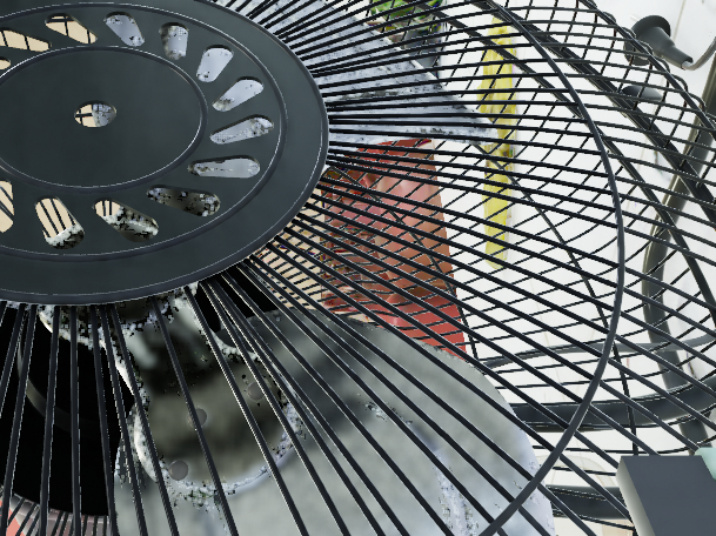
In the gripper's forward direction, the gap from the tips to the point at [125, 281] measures 0.07 m.
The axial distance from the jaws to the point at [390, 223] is 0.09 m.
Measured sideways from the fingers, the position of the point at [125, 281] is 0.03 m to the left.
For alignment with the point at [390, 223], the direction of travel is right.
